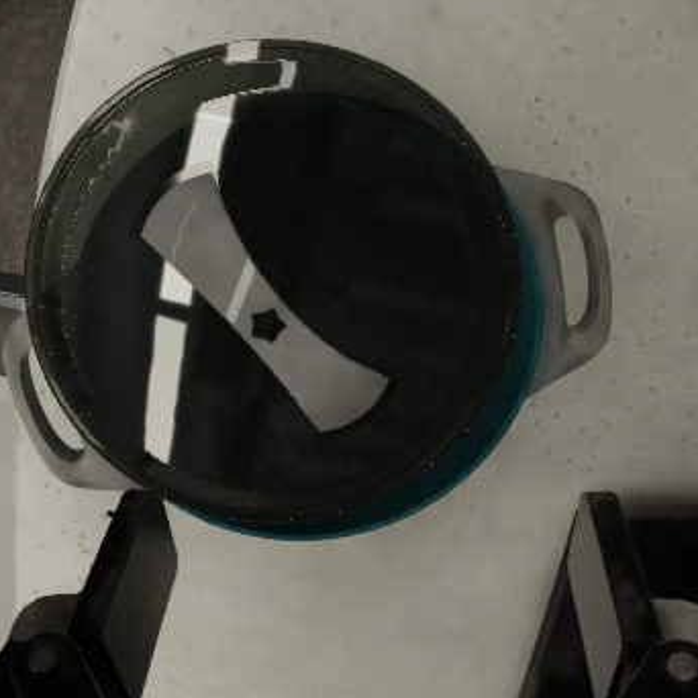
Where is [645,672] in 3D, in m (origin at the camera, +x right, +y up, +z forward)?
(0.041, -0.045, 0.091)

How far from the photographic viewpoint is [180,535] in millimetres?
282

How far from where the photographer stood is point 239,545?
0.286 metres

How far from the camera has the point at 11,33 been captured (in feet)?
3.197

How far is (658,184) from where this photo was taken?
9.84 inches

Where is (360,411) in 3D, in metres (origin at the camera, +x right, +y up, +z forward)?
(0.002, -0.014, 0.165)

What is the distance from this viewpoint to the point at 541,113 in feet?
0.781

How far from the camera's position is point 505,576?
0.999 feet

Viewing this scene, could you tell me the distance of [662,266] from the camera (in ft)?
0.857

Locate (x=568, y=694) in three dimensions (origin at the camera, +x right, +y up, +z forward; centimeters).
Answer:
(10.4, -16.5, 31.8)

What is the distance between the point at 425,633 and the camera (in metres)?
0.312

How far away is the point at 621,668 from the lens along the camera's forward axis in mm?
102
